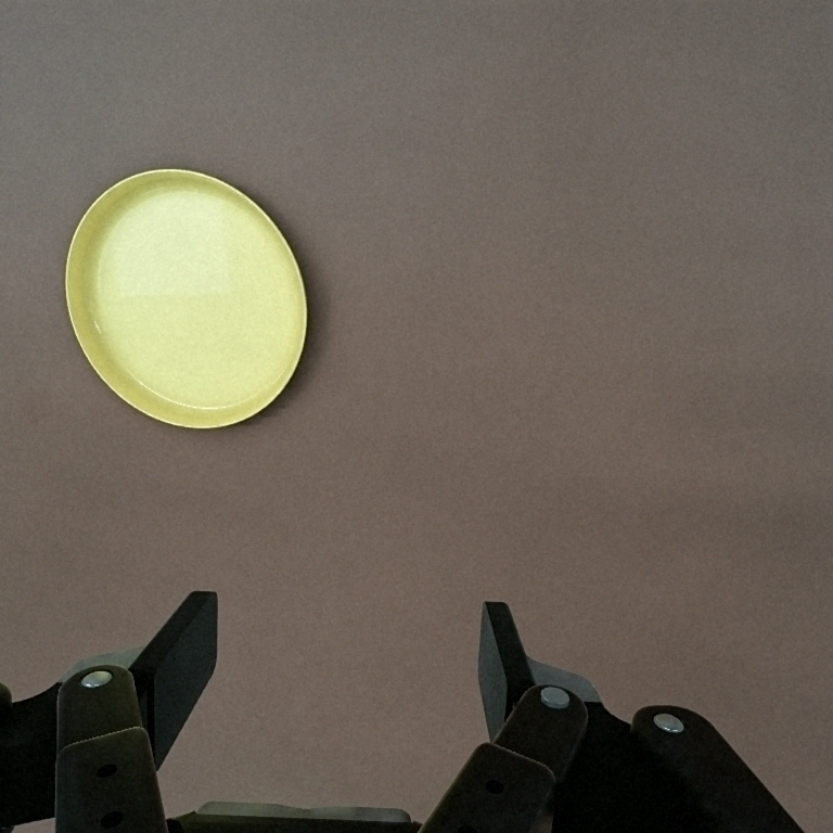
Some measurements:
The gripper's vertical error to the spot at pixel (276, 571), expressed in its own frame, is 0.128 m down.
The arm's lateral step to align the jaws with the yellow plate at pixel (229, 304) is 0.117 m to the left.
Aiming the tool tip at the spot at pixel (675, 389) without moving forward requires 0.200 m to the right and 0.034 m up.
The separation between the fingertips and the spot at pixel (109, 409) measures 0.404 m.
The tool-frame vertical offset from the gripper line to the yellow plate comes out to 0.094 m up.
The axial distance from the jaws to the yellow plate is 0.299 m.
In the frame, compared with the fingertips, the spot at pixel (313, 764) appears lower.
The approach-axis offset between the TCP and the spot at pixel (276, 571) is 0.331 m.
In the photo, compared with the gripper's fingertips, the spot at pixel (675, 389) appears higher.
